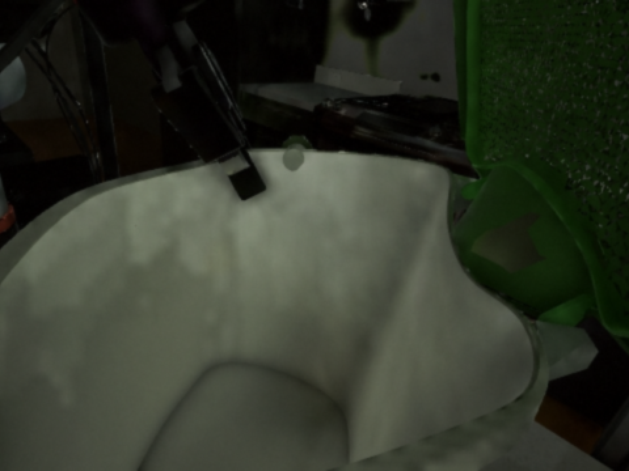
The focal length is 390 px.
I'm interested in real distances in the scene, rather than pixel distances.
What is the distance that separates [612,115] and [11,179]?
3.018 ft

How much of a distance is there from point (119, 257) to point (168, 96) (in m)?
0.10

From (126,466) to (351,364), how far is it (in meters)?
0.18

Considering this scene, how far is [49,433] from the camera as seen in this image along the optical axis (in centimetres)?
17.6

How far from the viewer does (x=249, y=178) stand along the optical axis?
11.32 inches

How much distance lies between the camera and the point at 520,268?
0.14 metres

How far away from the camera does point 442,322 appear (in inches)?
6.60

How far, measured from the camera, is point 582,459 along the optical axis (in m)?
0.34

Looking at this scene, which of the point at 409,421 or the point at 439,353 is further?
the point at 409,421

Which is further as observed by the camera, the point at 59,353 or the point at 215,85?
the point at 215,85

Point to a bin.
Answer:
(358, 366)

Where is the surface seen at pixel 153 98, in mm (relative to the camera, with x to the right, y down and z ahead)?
(-86, -73, 206)

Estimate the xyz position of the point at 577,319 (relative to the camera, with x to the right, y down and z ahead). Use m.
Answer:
(0.079, 0.025, 0.119)

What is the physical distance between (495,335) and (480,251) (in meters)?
0.04

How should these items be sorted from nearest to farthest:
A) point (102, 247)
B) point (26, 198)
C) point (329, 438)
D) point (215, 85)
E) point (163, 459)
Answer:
point (102, 247) < point (215, 85) < point (163, 459) < point (329, 438) < point (26, 198)

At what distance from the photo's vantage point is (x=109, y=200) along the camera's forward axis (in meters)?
0.21

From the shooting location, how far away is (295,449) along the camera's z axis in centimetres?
30.5

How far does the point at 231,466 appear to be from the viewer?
287mm
